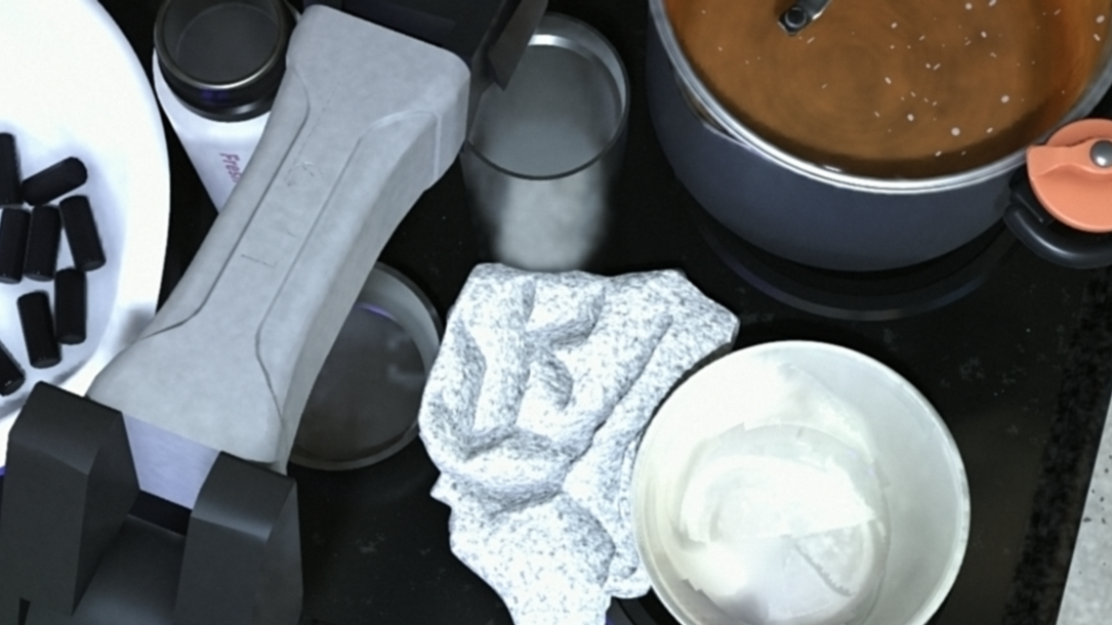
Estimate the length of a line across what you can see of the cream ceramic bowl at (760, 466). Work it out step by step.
Real size ≈ 15.7 cm
Opposite edges: (629, 507), (970, 507)
Apparent size = 970 - 629 = 341 px
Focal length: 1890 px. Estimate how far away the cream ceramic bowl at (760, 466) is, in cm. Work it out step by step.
Depth = focal length * real size / apparent size = 1890 * 15.7 / 341 = 87.0 cm
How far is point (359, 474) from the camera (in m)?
0.969
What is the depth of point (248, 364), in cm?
61.4
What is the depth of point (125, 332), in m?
0.837
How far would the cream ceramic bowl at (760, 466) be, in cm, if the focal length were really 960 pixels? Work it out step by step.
Depth = focal length * real size / apparent size = 960 * 15.7 / 341 = 44.2 cm
